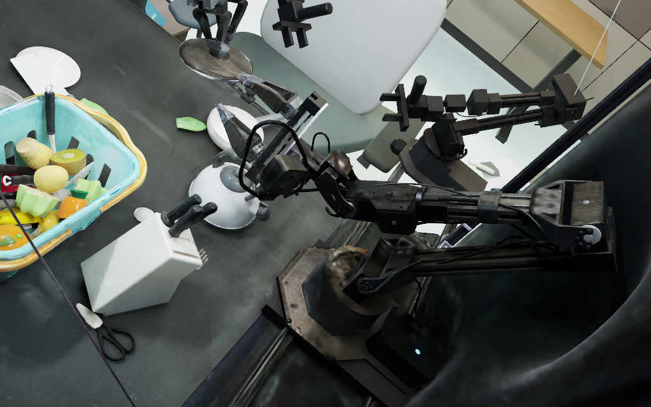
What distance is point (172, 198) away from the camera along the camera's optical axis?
0.874m

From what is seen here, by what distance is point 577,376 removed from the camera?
42.0 centimetres

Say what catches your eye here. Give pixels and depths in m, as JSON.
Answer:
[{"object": "light blue basket", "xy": [74, 110], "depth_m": 0.724}, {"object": "yellow toy food", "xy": [36, 154], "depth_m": 0.709}, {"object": "kitchen utensil", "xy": [47, 94], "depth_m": 0.696}, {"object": "white box", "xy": [131, 268], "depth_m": 0.668}]

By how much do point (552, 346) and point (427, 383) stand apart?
23.1 centimetres

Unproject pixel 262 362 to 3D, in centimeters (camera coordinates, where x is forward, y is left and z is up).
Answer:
(75.2, 9.2, -23.0)

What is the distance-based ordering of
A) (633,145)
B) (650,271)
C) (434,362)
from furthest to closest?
(434,362)
(633,145)
(650,271)

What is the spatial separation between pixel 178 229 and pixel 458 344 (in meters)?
0.465

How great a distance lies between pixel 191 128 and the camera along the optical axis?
0.987m

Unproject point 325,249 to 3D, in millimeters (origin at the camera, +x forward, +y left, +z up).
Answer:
(919, 1, -82)

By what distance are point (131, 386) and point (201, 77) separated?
66.2cm

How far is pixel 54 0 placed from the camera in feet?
3.362

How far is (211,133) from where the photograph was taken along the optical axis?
3.197 ft

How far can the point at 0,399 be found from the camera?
59.1 centimetres

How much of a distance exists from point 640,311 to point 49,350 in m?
0.647

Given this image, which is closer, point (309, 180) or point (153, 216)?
point (153, 216)

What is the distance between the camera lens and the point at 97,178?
2.495 feet

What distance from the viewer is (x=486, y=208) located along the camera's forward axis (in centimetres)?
62.6
